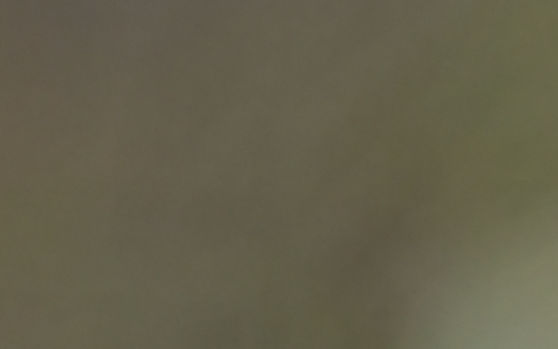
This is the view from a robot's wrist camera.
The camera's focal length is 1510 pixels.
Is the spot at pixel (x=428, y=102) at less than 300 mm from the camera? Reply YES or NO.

YES

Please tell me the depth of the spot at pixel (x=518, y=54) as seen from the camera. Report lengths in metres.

The camera is 0.121 m from the spot at pixel (x=518, y=54).

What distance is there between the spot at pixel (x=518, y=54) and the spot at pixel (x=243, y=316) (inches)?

About 1.2 in.

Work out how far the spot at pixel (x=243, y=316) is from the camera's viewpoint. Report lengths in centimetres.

Somewhere near 12.6 cm.

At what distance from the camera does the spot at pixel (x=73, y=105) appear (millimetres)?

About 118 mm from the camera.

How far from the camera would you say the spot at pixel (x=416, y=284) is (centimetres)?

12.7 cm from the camera.

